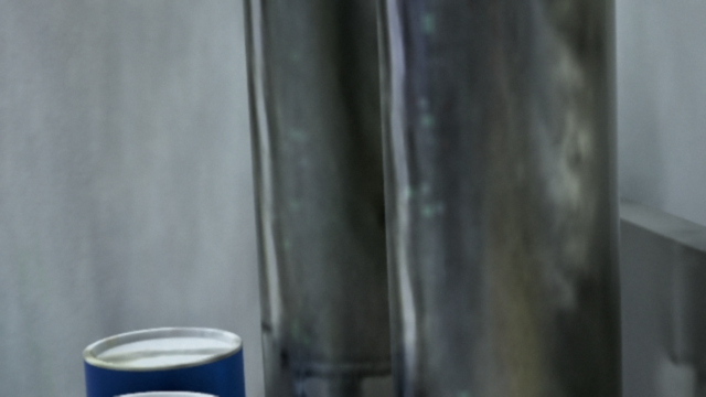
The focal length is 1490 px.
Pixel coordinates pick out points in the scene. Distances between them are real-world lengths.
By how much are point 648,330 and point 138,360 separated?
0.185 m

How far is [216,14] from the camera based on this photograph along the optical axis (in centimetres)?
47.9

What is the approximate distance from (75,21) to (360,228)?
0.135 meters

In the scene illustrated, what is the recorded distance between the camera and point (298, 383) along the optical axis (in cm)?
38.5

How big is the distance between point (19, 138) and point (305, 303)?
131 millimetres

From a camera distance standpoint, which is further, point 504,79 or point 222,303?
point 222,303

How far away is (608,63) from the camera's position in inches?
11.78

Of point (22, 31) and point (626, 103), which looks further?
point (626, 103)

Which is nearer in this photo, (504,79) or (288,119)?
(504,79)

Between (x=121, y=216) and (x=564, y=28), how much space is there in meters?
0.215

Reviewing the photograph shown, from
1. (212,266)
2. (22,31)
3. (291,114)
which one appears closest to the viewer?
(291,114)

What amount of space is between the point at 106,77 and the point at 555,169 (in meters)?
0.207

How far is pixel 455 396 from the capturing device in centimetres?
30.1

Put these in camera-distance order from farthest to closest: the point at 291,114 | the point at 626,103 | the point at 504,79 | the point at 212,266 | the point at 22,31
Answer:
1. the point at 626,103
2. the point at 212,266
3. the point at 22,31
4. the point at 291,114
5. the point at 504,79

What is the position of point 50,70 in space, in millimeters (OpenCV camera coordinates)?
(-93, -40, 457)

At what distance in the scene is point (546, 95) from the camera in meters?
0.289

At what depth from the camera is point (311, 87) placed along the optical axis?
0.369 meters

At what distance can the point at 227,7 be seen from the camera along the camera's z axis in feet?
1.586

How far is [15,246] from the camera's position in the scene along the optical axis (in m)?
0.468

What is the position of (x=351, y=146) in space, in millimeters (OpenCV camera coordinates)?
(0, -13, 370)

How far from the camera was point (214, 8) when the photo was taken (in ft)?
1.570

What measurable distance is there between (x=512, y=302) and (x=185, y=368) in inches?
4.06

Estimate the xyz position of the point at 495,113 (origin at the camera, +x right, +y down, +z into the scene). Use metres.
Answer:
(0.028, -0.017, 0.289)
